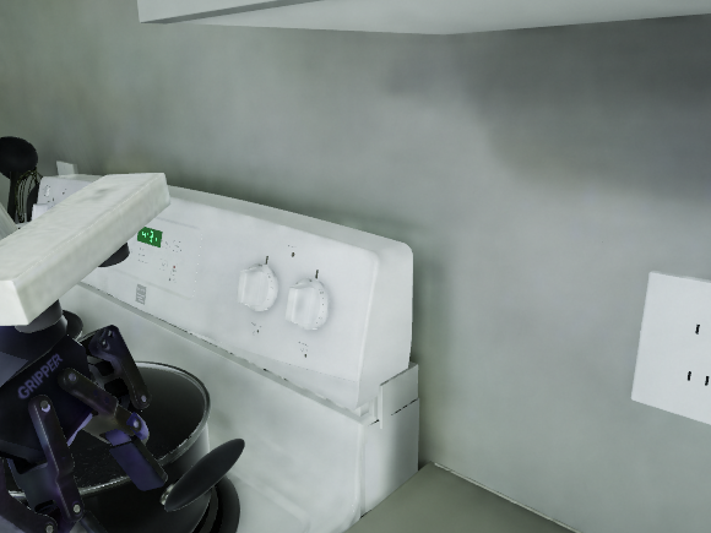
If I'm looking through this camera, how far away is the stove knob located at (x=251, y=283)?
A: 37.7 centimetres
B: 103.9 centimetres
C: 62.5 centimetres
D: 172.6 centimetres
C

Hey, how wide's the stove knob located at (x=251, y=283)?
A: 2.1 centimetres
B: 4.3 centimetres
B

